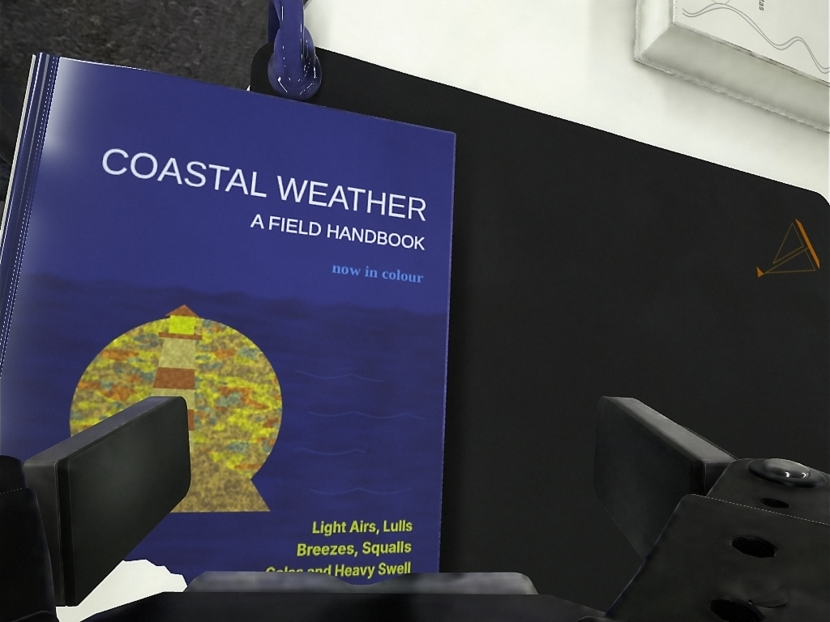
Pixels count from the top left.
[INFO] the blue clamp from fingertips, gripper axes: Left 6 centimeters; up 13 centimeters; forward 16 centimeters
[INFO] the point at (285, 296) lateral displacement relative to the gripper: Left 5 centimeters
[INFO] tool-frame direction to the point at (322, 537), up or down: Down
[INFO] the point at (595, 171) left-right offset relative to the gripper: Right 12 centimeters
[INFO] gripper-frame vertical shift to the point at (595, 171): Up 10 centimeters
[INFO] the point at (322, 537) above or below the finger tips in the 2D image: Below
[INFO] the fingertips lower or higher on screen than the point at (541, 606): Higher
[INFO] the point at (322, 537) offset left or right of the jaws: Left 3 centimeters
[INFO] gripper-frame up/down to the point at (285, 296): Up 2 centimeters
